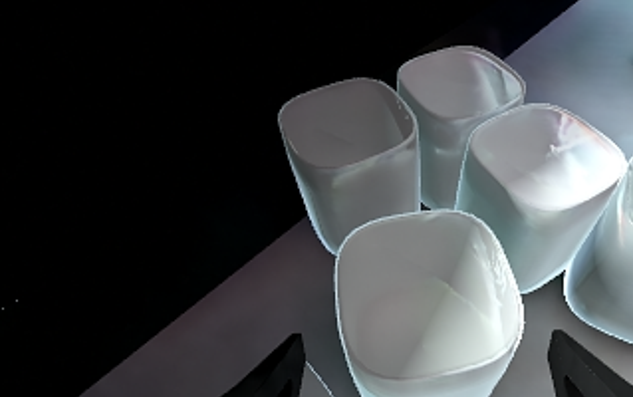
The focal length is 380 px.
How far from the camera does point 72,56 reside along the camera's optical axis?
1.035 metres

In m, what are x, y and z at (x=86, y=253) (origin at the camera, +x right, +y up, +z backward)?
(-0.602, -0.161, -1.324)

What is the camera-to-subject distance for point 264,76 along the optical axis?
134.0 centimetres

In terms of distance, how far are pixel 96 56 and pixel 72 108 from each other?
13.7 cm

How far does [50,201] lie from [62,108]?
254 mm

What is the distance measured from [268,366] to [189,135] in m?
1.251

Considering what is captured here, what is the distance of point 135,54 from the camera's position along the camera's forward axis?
1.101 meters

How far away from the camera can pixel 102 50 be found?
3.472 ft

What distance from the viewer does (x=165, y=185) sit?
1.352 meters

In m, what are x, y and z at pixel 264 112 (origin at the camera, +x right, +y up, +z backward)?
(-0.124, 0.300, -1.417)

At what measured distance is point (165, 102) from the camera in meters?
1.207

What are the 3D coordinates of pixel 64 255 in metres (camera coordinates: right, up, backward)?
(-0.636, -0.160, -1.289)

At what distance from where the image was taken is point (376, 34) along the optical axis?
1525 mm

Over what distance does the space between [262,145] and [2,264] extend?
74.5 cm

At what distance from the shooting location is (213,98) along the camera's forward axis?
128.0 cm

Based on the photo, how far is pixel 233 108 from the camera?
4.388 ft
